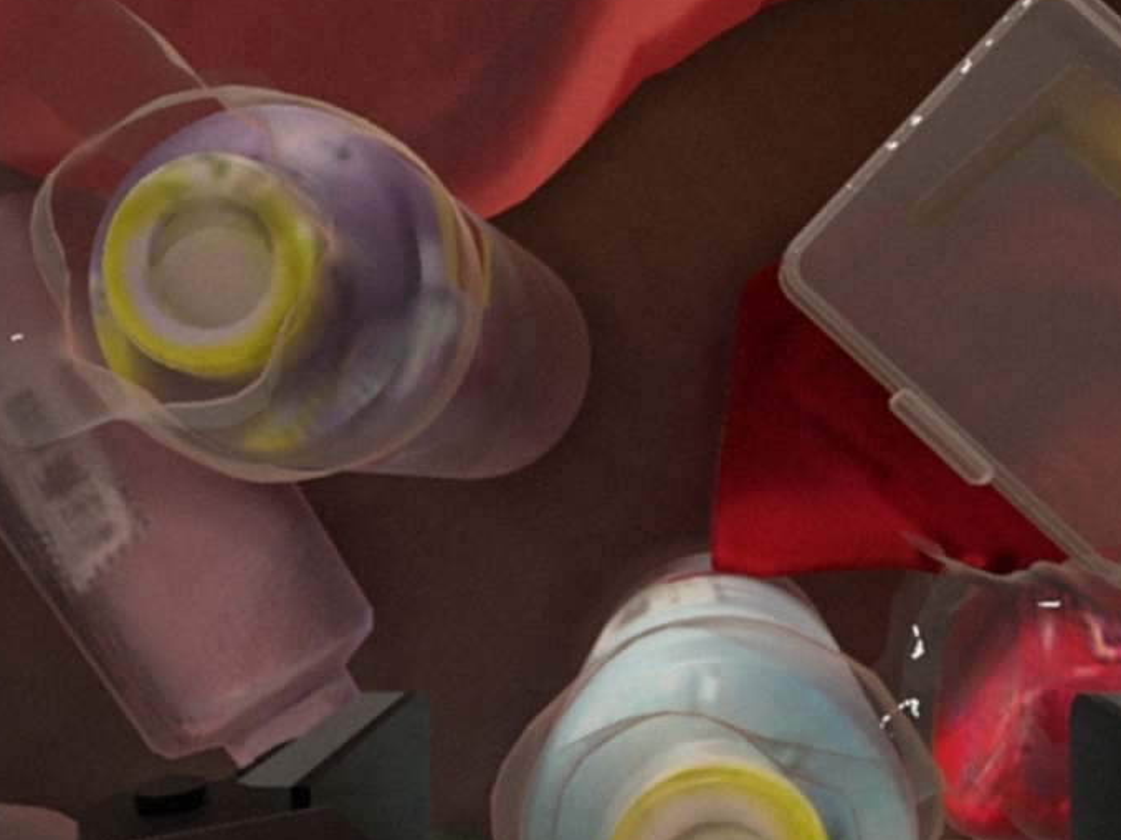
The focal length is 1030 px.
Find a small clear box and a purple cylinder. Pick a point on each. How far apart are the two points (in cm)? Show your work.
Small clear box: at (984, 253), depth ≈ 18.4 cm
Purple cylinder: at (124, 296), depth ≈ 11.9 cm
Offset in the image plane ≈ 11.9 cm
Depth offset = 18.4 − 11.9 = 6.5 cm
Total distance = √(offset in the image plane² + depth offset²) = √(11.9² + 6.5²) = 13.6 cm
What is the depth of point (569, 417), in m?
0.227
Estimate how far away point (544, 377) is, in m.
0.193
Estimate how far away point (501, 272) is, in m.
0.163
